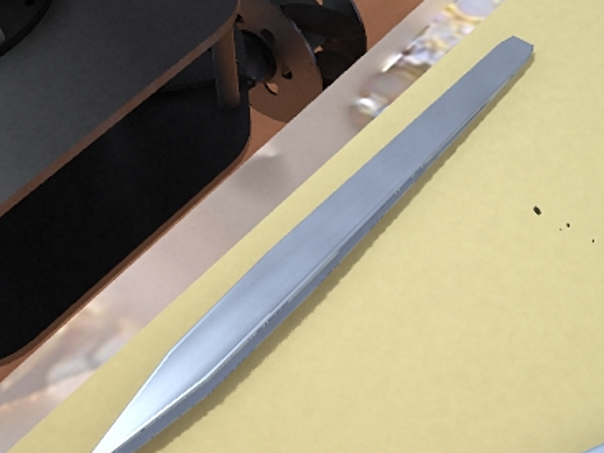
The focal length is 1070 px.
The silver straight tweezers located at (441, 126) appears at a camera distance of 25 cm.
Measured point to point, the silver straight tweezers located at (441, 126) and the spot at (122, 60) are 59 cm apart.
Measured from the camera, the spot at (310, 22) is 104 cm away.
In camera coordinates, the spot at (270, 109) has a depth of 116 cm.
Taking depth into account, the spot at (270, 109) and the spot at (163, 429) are 96 cm apart.
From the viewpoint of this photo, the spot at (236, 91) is 98 cm away.
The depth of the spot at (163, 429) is 21 cm.
